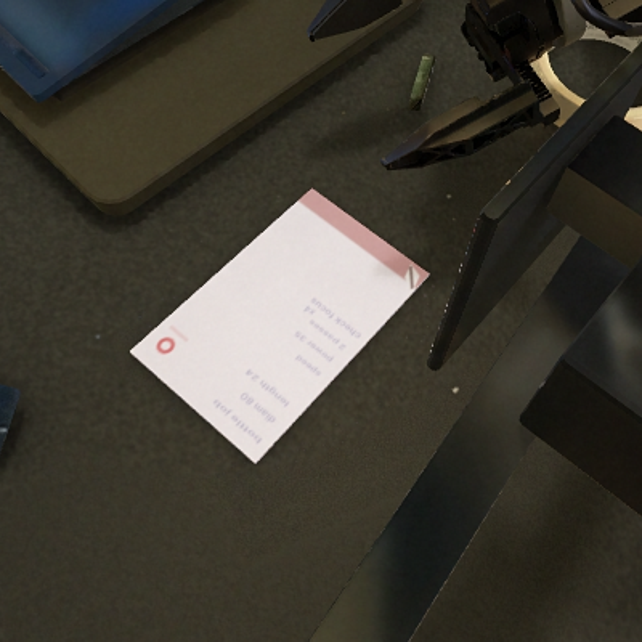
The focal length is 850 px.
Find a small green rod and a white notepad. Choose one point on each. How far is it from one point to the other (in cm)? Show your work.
Small green rod: at (421, 79), depth ≈ 51.3 cm
White notepad: at (243, 318), depth ≈ 44.1 cm
Offset across the image ≈ 17.5 cm
Depth offset = 51.3 - 44.1 = 7.2 cm
Distance = √(offset across the image² + depth offset²) = √(17.5² + 7.2²) = 18.9 cm
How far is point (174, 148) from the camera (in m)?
0.47
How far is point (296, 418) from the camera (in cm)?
41.8
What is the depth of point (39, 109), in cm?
47.3
